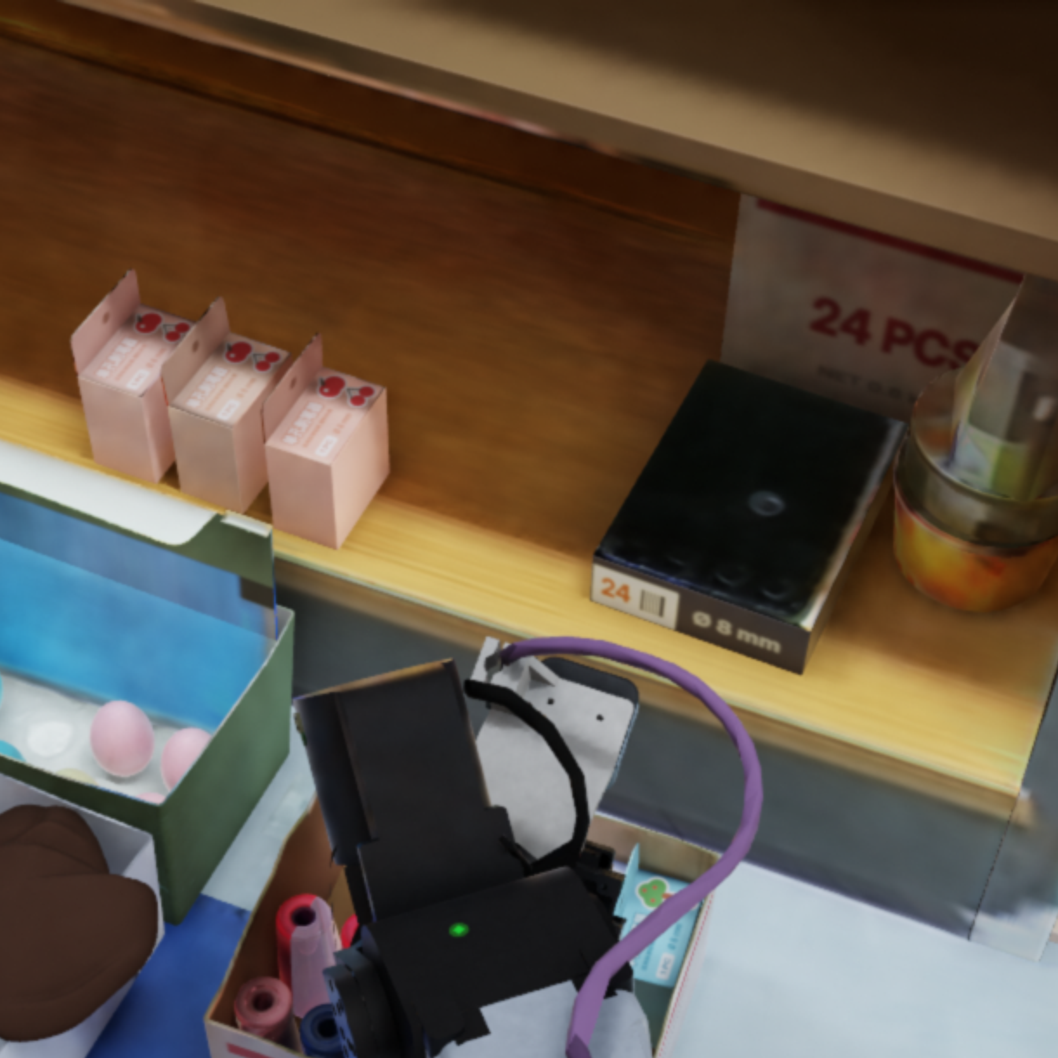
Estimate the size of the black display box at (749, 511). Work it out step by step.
True size ≈ 10.8 cm
Edge pixels: (640, 473), (859, 551)
Size in the image = √((859 − 640)² + (551 − 473)²) = 232 px
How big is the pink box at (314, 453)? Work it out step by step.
True size ≈ 7.7 cm
Edge pixels: (272, 518), (364, 380)
Size in the image = √((364 − 272)² + (518 − 380)²) = 166 px
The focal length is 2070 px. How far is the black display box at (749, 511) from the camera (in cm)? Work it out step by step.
Depth = focal length × true size ÷ size in the image = 2070 × 10.8 ÷ 232 = 96.4 cm
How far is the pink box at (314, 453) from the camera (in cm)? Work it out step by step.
Depth = focal length × true size ÷ size in the image = 2070 × 7.7 ÷ 166 = 96.0 cm
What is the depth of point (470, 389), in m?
1.033
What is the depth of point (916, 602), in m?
0.962
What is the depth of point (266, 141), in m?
1.147
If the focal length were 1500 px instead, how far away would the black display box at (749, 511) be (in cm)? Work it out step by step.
Depth = focal length × true size ÷ size in the image = 1500 × 10.8 ÷ 232 = 69.8 cm
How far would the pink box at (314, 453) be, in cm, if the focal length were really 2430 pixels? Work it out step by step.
Depth = focal length × true size ÷ size in the image = 2430 × 7.7 ÷ 166 = 112.7 cm
